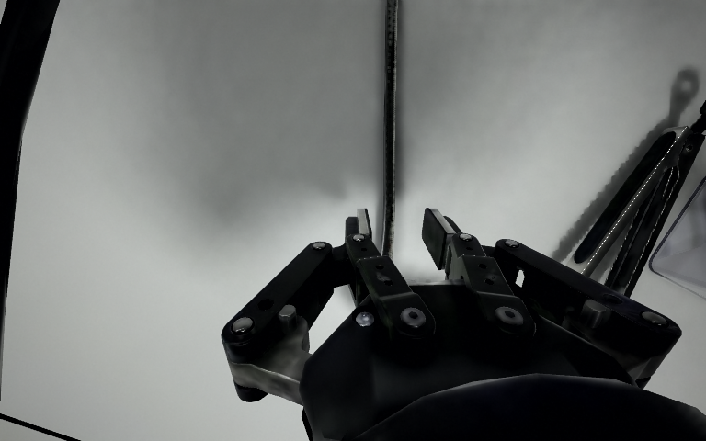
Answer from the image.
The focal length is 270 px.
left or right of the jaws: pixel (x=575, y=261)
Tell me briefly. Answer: Right.
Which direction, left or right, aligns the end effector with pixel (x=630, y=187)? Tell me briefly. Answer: Right, I think.
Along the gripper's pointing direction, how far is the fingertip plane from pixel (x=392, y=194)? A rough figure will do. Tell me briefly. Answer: Still 3 cm.
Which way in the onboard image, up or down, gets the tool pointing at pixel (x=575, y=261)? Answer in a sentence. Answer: Go down to aim at pixel (x=575, y=261).
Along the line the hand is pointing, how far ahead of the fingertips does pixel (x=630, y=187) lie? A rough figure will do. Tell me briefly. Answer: Looks like 4 cm.
